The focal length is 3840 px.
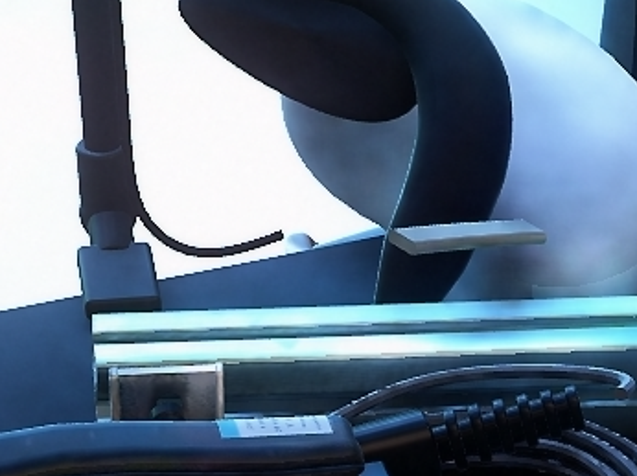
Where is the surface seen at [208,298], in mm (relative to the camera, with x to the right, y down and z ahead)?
(-43, 24, 1508)

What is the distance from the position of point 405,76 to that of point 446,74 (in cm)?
2.6

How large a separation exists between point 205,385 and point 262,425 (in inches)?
2.82

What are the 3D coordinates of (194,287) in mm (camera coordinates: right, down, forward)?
(-49, 20, 1516)

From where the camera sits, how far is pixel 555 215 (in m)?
1.440

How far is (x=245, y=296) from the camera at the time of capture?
59.41 inches

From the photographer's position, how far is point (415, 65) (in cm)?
144.6

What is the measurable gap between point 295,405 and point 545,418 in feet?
0.394

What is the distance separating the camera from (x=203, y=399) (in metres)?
1.356

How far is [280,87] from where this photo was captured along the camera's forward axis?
1.459m

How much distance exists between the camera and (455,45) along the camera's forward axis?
1.437 m

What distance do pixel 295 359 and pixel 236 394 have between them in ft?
0.082

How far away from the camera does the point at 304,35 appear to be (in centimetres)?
146.1

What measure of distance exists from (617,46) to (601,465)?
1.422 ft

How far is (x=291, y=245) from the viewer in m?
2.246

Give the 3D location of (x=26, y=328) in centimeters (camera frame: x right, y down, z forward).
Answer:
(-11.3, 3.5, 148.8)

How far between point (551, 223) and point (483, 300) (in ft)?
0.127

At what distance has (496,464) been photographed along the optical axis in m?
1.343
